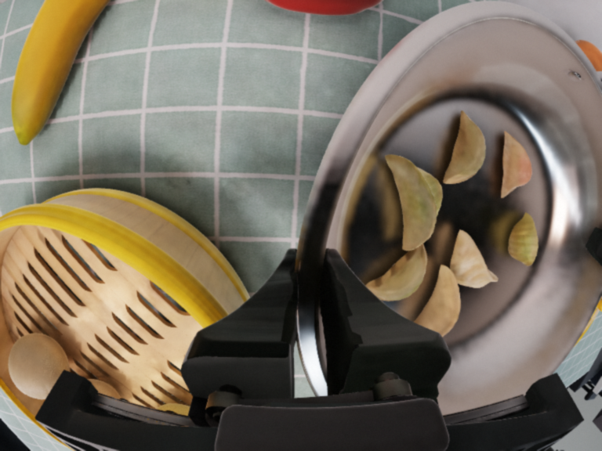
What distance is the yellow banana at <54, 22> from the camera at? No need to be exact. Approx. 9 centimeters.
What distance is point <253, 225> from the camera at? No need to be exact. Approx. 17 centimeters.
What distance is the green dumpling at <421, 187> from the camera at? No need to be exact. Approx. 14 centimeters.
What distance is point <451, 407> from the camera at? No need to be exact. Approx. 17 centimeters.
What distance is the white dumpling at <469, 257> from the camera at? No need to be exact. Approx. 17 centimeters.
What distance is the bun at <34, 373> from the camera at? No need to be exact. Approx. 11 centimeters.
